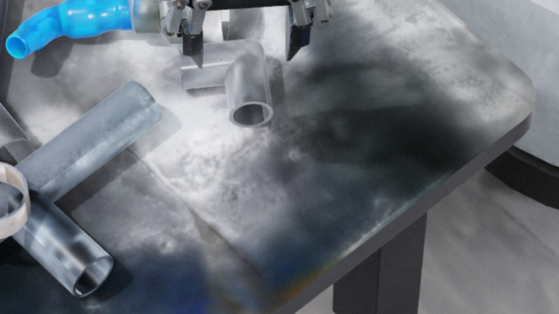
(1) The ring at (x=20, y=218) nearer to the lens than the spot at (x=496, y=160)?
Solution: Yep
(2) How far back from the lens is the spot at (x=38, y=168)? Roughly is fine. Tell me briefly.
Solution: 5 feet.
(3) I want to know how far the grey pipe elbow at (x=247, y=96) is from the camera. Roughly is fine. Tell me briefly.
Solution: About 5 feet from the camera.
